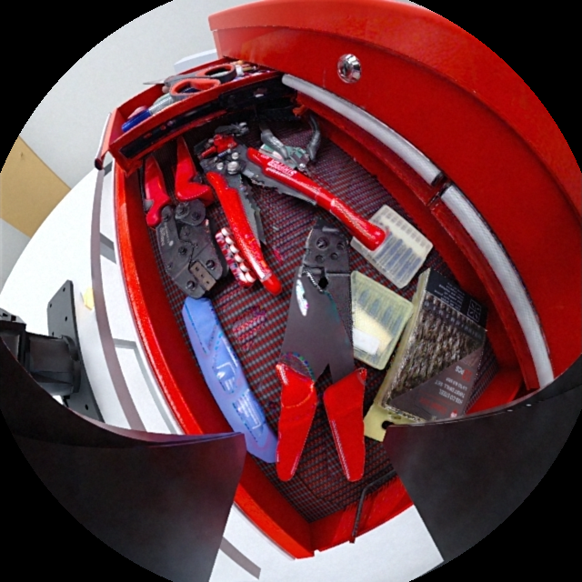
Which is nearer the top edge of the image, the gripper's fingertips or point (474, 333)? point (474, 333)
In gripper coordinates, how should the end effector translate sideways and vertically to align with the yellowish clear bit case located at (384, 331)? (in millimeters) right 48mm, then up 30mm
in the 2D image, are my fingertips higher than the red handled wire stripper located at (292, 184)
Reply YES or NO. NO
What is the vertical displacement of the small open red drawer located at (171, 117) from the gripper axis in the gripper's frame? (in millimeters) up 209mm
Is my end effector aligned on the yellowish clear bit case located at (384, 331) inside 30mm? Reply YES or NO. NO
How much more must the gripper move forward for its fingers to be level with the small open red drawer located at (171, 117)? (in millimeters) approximately 84mm
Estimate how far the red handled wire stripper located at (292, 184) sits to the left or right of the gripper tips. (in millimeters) left 10mm
